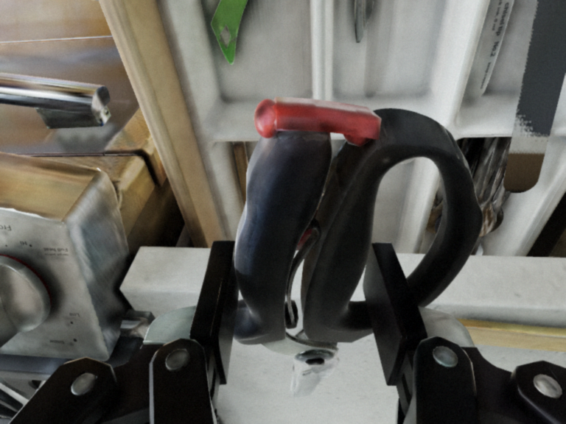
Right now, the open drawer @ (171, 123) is 6.4in from the gripper tips.
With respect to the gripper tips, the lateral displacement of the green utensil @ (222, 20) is 2.0in left.
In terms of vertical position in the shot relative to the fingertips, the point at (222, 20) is further up.
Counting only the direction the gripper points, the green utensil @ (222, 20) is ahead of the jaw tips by 7.9in.
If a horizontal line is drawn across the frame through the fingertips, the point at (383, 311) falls below it.
